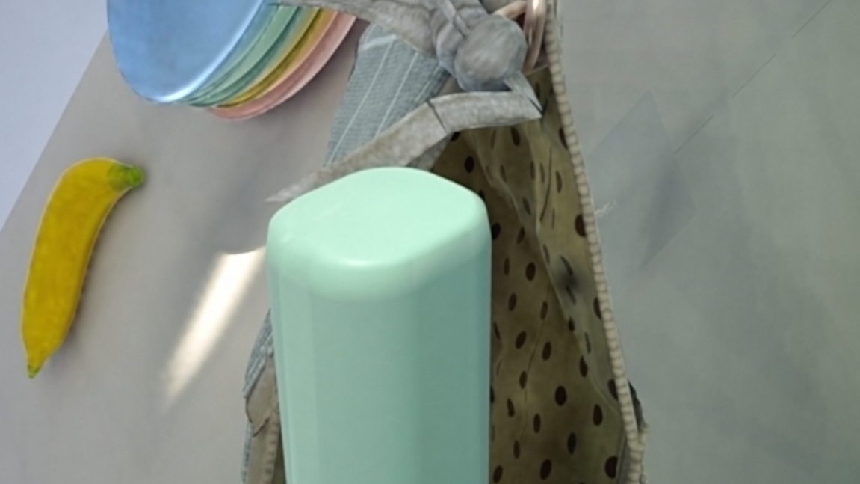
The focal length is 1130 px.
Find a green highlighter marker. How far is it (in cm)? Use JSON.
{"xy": [358, 453], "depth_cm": 11.4}
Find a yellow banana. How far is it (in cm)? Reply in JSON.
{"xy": [54, 242], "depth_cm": 68.9}
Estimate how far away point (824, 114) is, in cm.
31.6
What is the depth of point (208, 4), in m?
0.524
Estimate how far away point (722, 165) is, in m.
0.341
